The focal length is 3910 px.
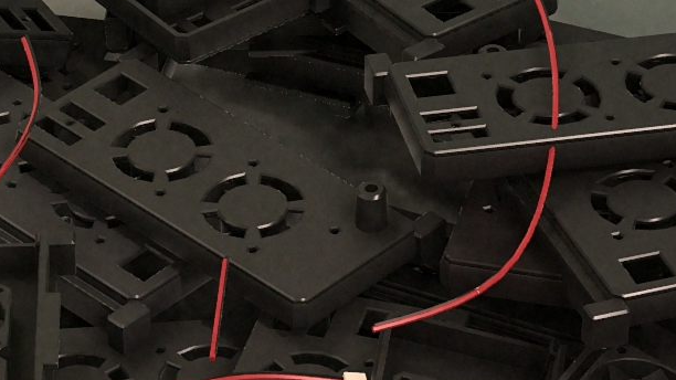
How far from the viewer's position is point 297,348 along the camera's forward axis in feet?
4.078

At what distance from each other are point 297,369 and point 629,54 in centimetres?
15.4

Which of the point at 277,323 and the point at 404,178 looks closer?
the point at 277,323

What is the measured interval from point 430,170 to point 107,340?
4.89 inches

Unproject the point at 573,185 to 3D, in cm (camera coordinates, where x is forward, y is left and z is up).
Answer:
(124.1, -7.5, 0.2)

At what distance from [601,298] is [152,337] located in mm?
160

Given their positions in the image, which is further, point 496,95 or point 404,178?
point 404,178

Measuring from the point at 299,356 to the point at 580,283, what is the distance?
0.098 meters

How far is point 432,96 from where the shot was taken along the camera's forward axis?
4.116 feet

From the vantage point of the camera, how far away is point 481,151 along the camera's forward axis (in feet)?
4.041

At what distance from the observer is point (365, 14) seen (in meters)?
1.327

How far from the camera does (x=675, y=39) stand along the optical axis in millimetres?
1286

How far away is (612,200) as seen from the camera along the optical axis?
4.047 feet

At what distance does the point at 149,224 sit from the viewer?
1275 millimetres

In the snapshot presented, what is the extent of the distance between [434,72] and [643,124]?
72 millimetres

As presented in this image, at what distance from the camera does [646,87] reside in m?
1.261

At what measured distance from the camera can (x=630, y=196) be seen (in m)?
1.236

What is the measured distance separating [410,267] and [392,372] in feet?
0.198

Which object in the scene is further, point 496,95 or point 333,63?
point 333,63

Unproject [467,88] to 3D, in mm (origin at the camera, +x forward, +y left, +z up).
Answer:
(1259, -42, 33)

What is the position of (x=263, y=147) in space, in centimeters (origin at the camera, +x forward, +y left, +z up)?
(129.9, 2.5, 1.4)
